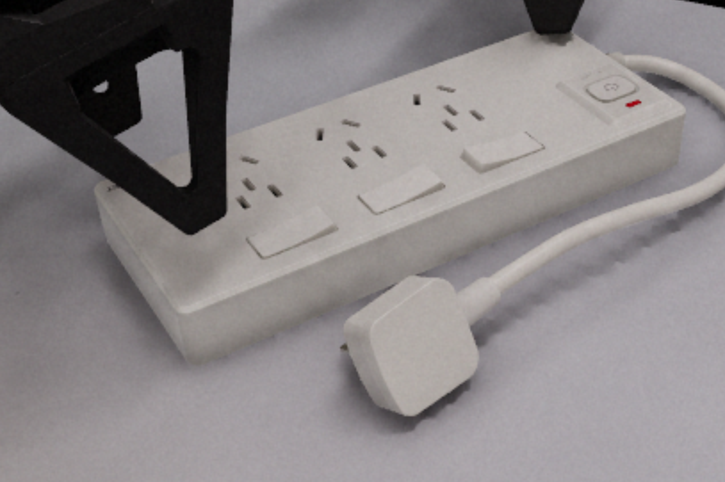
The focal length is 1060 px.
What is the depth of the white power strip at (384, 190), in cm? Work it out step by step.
Real size ≈ 21.3 cm
Edge pixels: (134, 279), (664, 92)
Size in the image = √((664 − 134)² + (279 − 92)²) = 562 px
Depth = focal length × real size / size in the image = 1060 × 21.3 / 562 = 40.2 cm
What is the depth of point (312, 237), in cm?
36.2
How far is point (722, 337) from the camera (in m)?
0.357
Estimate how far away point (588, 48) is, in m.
0.442
